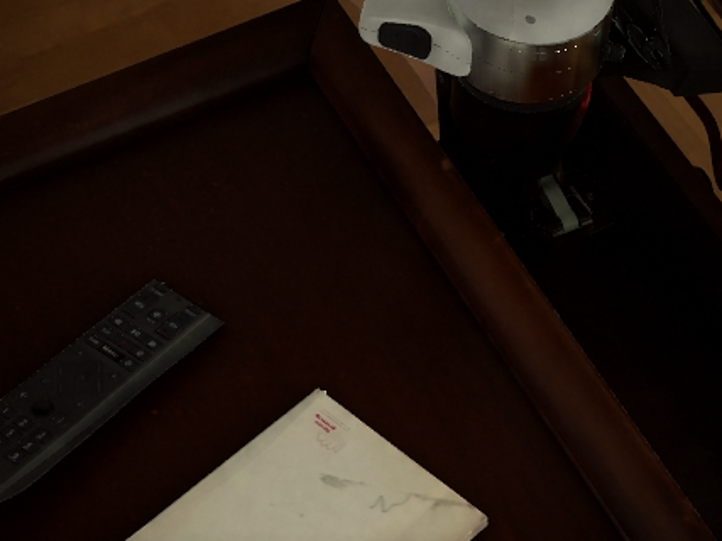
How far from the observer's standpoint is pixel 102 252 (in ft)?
5.246

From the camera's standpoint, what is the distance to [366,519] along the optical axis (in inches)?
57.41

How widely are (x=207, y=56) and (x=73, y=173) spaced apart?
103 millimetres

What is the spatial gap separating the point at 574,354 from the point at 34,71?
123.0 centimetres

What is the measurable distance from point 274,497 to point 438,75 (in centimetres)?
29.5

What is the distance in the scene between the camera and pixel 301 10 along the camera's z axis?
167.6cm

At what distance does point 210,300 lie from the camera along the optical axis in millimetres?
1571

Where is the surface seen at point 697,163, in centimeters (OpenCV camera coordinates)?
(29.3, -9.3, 250.6)

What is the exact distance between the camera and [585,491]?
1.470m

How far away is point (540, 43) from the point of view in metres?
1.479

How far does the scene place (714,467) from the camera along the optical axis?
1628mm

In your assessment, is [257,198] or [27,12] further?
[27,12]

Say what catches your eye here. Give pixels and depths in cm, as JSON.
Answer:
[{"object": "dark grey remote control", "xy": [22, 426], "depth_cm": 149.2}]

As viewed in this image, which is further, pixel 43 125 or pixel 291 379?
pixel 43 125

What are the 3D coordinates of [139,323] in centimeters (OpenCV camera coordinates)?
(-11.8, 2.8, 154.1)

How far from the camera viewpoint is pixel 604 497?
57.28 inches

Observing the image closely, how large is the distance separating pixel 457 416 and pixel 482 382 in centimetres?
2.6
